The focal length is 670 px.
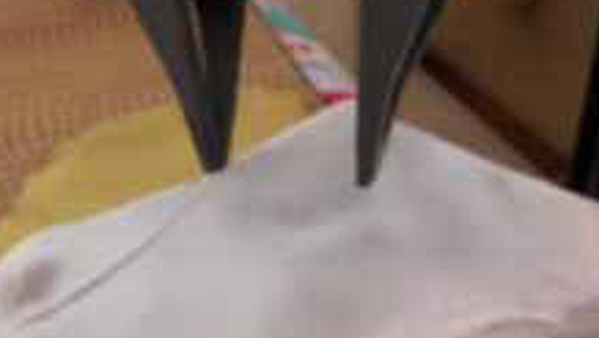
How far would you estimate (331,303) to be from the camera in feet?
0.827

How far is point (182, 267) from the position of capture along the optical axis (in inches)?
11.01

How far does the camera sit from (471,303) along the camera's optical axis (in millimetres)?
248

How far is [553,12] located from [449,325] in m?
1.328

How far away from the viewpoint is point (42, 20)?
0.997 m

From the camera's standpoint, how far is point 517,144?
5.320 ft

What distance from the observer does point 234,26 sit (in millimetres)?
241

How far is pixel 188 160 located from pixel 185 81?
0.305 meters

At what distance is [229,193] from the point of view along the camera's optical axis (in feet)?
1.070

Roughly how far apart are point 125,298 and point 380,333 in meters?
0.107

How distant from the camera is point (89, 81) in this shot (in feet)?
2.498

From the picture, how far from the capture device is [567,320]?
252mm

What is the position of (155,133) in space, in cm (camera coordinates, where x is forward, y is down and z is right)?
(55.5, -2.9, -12.1)

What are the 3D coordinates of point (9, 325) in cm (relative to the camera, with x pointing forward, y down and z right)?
(27.4, 6.7, -12.5)

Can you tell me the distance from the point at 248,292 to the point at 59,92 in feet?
1.829

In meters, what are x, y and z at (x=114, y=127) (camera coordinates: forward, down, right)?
(0.573, -0.035, -0.161)
